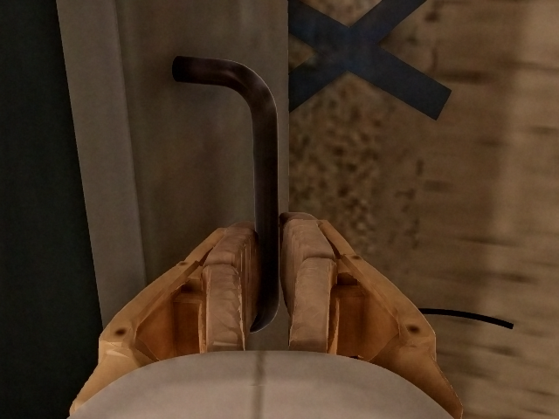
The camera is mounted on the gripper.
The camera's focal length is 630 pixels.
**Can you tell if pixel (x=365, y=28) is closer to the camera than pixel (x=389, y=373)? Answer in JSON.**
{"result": false}

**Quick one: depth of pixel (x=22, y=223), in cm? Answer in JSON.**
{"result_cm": 34.2}

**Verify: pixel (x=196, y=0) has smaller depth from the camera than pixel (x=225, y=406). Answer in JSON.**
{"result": false}

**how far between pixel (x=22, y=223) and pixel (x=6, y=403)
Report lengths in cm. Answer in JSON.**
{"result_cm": 14.4}

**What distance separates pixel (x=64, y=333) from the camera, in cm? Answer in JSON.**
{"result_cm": 36.6}

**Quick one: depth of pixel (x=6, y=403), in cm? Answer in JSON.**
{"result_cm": 41.1}

